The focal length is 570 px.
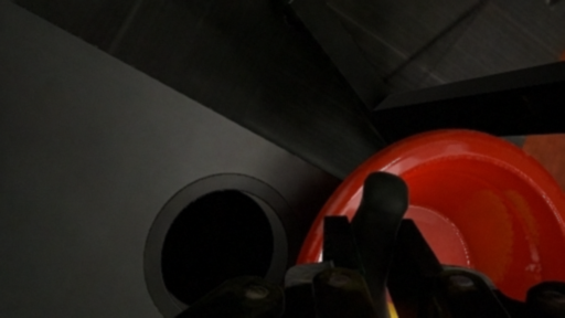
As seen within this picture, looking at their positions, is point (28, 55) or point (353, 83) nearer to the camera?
point (28, 55)

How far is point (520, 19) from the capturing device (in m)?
1.25

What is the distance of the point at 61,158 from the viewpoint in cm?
26.5

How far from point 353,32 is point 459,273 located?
3.381ft

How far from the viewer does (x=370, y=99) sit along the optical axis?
1.01 m

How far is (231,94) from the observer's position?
3.399ft

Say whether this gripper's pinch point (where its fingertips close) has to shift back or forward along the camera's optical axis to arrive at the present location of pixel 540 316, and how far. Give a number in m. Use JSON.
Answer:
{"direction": "back", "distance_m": 0.054}

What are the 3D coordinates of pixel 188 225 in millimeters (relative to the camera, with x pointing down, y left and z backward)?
(45, 64, -384)

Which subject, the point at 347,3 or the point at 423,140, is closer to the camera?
the point at 423,140

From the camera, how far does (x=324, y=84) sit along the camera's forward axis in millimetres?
1099

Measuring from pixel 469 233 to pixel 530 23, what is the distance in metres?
1.08

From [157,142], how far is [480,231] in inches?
7.60

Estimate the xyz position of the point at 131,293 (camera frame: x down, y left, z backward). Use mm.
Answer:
(66, 74, -278)

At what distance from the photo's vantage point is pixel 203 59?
101.7 centimetres

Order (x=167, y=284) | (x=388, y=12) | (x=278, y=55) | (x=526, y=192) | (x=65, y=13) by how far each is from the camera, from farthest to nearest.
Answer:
(x=388, y=12)
(x=278, y=55)
(x=65, y=13)
(x=167, y=284)
(x=526, y=192)

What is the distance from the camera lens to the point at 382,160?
0.869 feet

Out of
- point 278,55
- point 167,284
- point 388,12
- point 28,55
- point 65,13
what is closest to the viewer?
point 28,55

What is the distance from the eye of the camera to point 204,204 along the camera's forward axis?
15.25 inches

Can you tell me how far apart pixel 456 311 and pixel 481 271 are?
24.6 centimetres

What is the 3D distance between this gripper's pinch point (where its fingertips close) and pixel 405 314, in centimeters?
2.8

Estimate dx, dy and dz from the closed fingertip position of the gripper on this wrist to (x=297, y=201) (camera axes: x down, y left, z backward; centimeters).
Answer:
(-0.4, 1.7, -13.5)

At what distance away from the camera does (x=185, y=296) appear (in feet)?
1.26

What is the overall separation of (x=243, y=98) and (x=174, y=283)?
2.265 ft

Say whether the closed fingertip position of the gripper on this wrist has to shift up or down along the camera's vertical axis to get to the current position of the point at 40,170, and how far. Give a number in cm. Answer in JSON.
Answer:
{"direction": "up", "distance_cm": 2.1}

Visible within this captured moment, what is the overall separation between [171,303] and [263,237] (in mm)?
127

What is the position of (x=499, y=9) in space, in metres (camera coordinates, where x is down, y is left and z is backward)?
(-0.326, -0.473, -1.235)

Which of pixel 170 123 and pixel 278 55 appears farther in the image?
pixel 278 55
